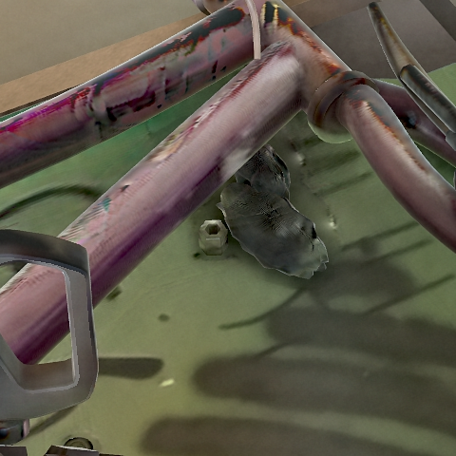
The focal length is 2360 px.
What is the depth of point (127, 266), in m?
1.299
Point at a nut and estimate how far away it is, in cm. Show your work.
Pixel: (214, 231)
Edge pixels: (213, 220), (213, 255)
Apparent span = 255 - 220 = 35 px
Actual span ≈ 2.1 cm
Depth = focal length × actual span / apparent span = 2360 × 2.1 / 35 = 141.6 cm
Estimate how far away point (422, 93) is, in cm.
134.9
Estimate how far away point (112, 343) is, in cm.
137.9
